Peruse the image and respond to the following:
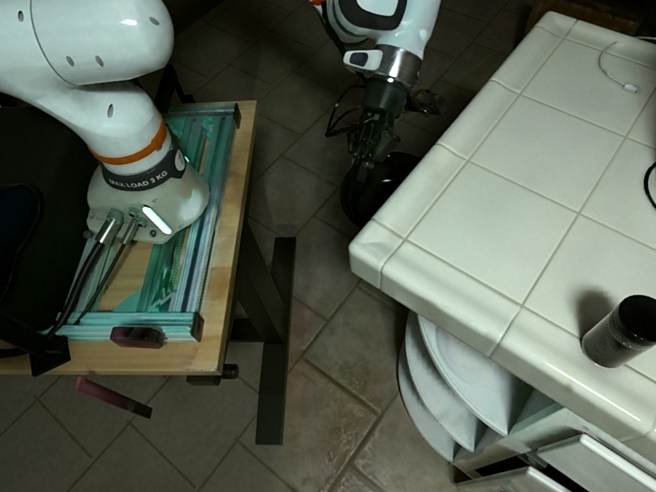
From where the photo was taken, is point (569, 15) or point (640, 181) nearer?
point (640, 181)

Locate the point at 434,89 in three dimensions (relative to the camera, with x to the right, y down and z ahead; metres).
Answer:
(0.475, -0.699, 1.995)

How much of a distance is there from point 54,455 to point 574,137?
157.3 centimetres

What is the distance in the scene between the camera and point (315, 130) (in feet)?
6.317

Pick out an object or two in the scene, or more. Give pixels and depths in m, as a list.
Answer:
- dark spice jar [607, 340]: 0.424 m

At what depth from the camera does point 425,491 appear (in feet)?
4.004

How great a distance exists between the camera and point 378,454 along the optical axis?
1.275 metres

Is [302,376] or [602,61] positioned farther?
[302,376]

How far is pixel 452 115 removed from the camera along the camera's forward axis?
1.908 meters

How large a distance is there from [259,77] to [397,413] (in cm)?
161.2

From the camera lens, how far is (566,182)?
0.580 m

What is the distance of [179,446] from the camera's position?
1.327m

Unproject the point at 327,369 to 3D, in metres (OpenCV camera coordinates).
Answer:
(-0.001, 0.388, 1.409)

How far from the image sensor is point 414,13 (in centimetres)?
72.8

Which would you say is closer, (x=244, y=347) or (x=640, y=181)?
(x=640, y=181)

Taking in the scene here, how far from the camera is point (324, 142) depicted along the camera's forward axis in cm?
188.8

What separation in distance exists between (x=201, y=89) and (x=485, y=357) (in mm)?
1844

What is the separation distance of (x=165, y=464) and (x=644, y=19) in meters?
2.411
